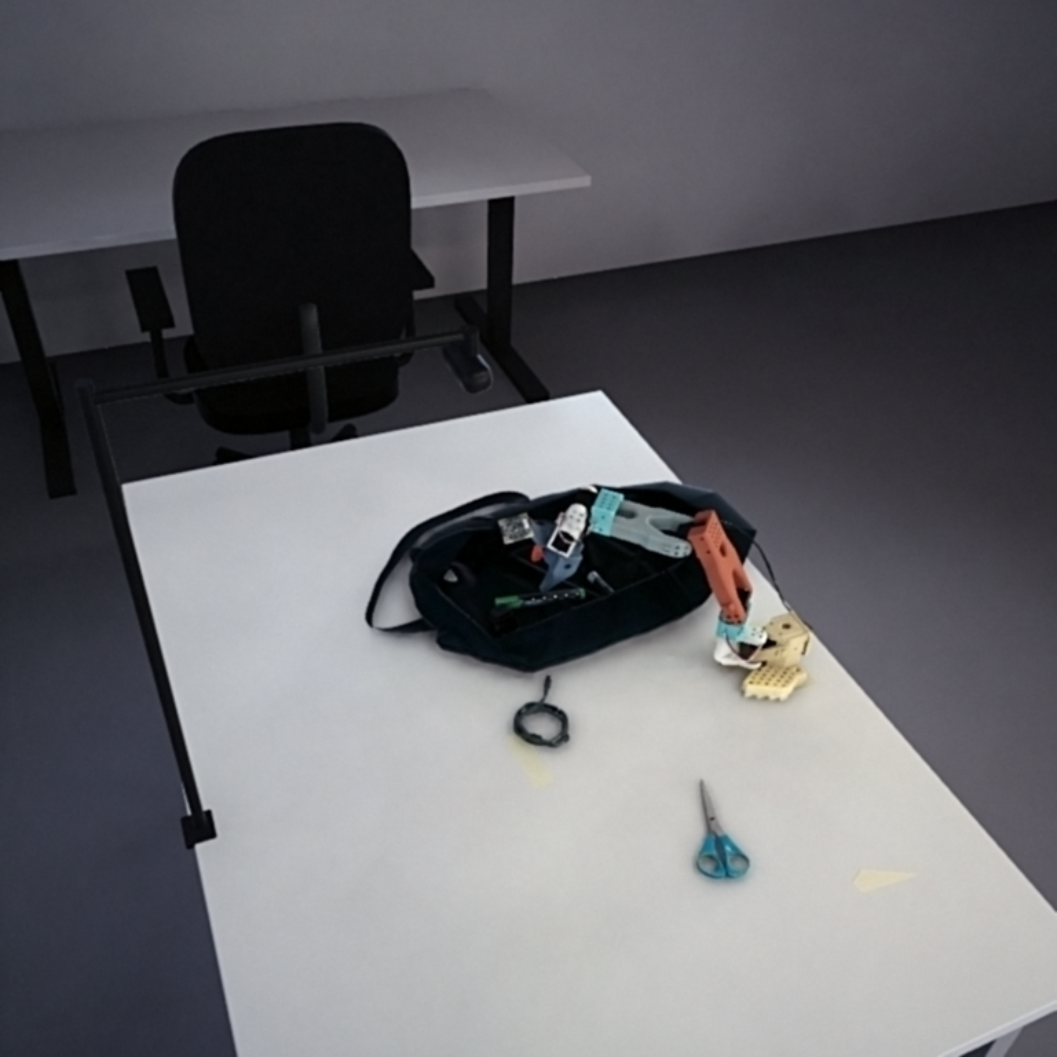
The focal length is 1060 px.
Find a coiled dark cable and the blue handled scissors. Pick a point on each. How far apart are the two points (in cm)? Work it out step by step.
Coiled dark cable: pixel (522, 734), depth: about 131.1 cm
Blue handled scissors: pixel (724, 841), depth: about 120.1 cm
Difference across the image: about 25.0 cm
Depth difference = 131.1 - 120.1 = 11.0 cm
Straight-line distance = sqrt(difference across the image^2 + depth difference^2) = sqrt(25.0^2 + 11.0^2) = 27.3 cm
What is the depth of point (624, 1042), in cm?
102.9
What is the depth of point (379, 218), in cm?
212.7
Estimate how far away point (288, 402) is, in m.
2.396
